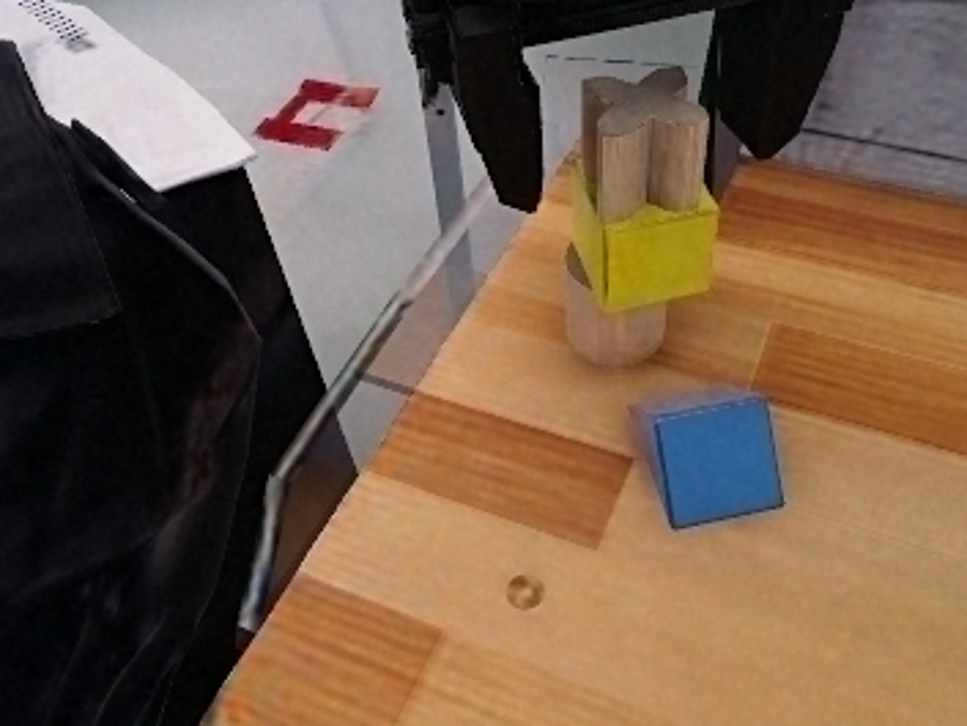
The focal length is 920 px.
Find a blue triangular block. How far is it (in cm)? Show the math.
Pixel: (724, 447)
Endpoints: (695, 392), (720, 520)
Span in the image = sqrt((720 - 695)^2 + (520 - 392)^2) = 130 px
True span ≈ 3.3 cm
Distance = focal length * true span / span in the image = 920 * 3.3 / 130 = 23.4 cm
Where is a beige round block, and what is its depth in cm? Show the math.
Pixel: (604, 332)
Endpoints: (564, 291), (656, 350)
Span in the image = sqrt((656 - 564)^2 + (350 - 291)^2) = 109 px
True span ≈ 3.1 cm
Distance = focal length * true span / span in the image = 920 * 3.1 / 109 = 26.2 cm
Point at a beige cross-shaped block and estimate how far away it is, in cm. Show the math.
Pixel: (636, 146)
Endpoints: (637, 82), (653, 204)
Span in the image = sqrt((653 - 637)^2 + (204 - 82)^2) = 123 px
True span ≈ 2.8 cm
Distance = focal length * true span / span in the image = 920 * 2.8 / 123 = 20.9 cm
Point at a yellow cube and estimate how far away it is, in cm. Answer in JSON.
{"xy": [645, 247], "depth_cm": 21.9}
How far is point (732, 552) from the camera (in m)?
0.218
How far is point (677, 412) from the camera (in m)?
0.222
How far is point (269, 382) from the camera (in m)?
0.475
